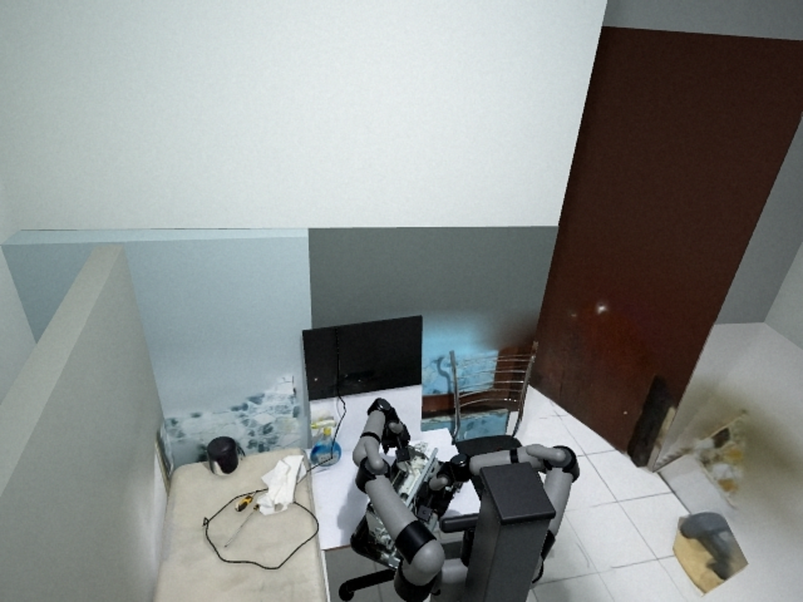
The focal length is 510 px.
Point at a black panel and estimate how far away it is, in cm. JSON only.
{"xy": [379, 345], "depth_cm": 188.6}
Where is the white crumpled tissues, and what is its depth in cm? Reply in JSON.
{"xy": [285, 468], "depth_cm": 187.4}
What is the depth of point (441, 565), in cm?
119.3
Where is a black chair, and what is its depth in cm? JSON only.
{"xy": [481, 448], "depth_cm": 210.4}
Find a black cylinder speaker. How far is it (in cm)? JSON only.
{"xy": [221, 455], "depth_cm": 180.4}
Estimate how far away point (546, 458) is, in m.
1.384
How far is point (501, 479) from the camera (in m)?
1.005
